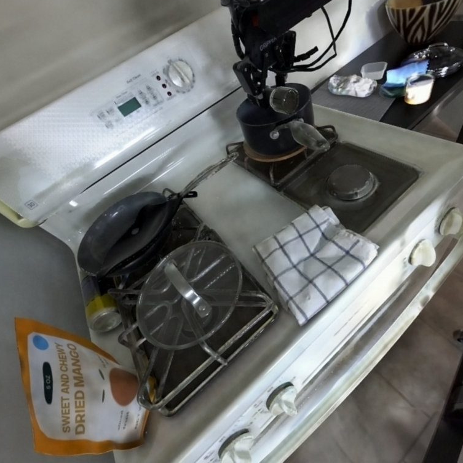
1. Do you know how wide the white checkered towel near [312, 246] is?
around 155 mm
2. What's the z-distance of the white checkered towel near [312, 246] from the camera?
around 408 mm
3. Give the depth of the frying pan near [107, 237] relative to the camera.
around 544 mm
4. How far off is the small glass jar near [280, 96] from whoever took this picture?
around 471 mm
